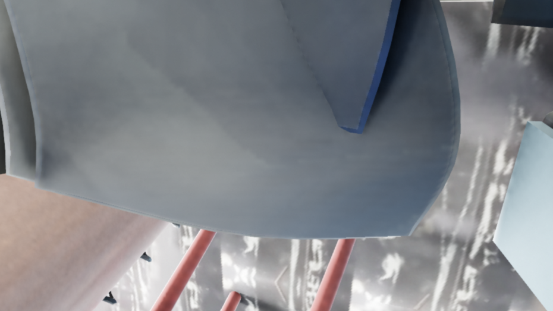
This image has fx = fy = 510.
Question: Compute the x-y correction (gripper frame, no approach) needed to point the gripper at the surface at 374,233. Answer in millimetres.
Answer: 25 millimetres right, then 20 millimetres down

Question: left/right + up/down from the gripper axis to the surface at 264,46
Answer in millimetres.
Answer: 3 millimetres right, then 17 millimetres up

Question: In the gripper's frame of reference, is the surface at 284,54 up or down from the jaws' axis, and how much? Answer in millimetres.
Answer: 16 millimetres up

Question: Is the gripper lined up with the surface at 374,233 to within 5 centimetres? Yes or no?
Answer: Yes

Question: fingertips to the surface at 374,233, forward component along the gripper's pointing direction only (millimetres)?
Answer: 15 millimetres

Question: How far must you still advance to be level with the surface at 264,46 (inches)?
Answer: 0.4 inches

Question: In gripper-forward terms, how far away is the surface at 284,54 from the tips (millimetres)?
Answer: 11 millimetres

